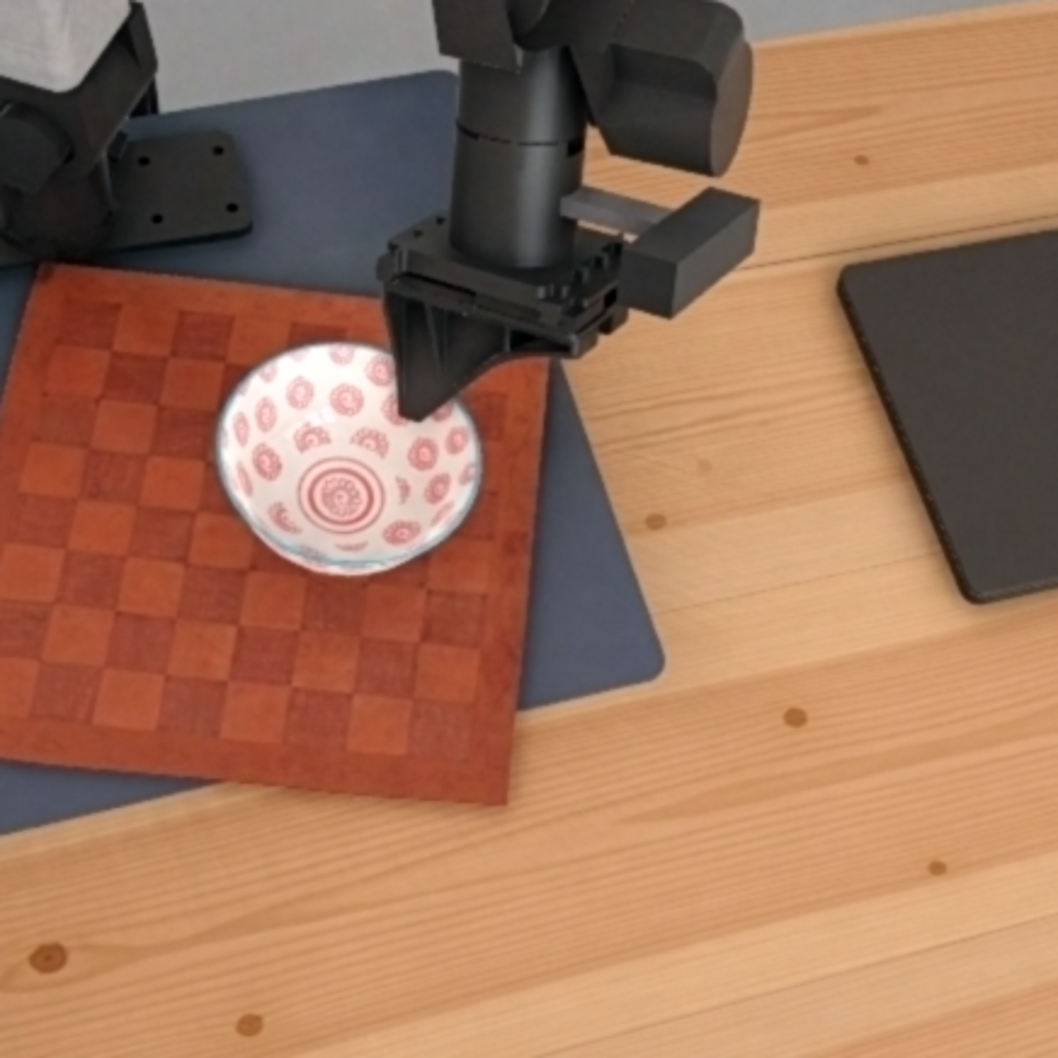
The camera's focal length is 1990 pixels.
the white bowl grip opening (inches): 4.7
